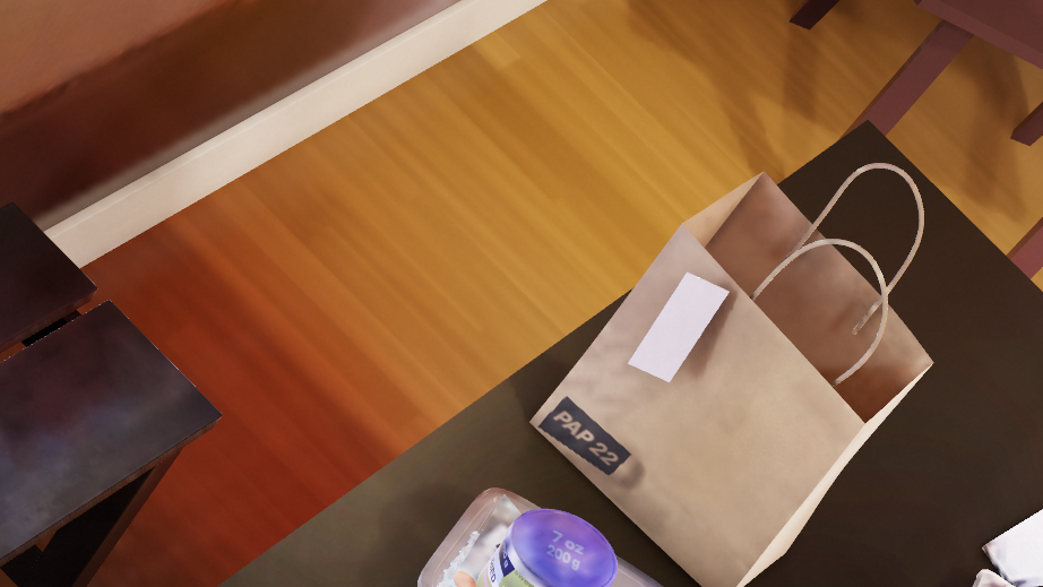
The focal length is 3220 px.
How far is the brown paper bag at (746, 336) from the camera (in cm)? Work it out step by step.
Physical size ≈ 22.0 cm
Edges: (652, 263), (872, 434)
Size in the image = √((872 - 652)² + (434 - 263)²) = 279 px
Depth = focal length × physical size / size in the image = 3220 × 22.0 / 279 = 253.9 cm
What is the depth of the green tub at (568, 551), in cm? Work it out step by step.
Physical size ≈ 8.8 cm
Edges: (513, 522), (610, 586)
Size in the image = √((610 - 513)² + (586 - 522)²) = 116 px
Depth = focal length × physical size / size in the image = 3220 × 8.8 / 116 = 244.3 cm
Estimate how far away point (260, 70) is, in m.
3.624
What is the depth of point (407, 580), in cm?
252.3
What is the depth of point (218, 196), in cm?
381.9
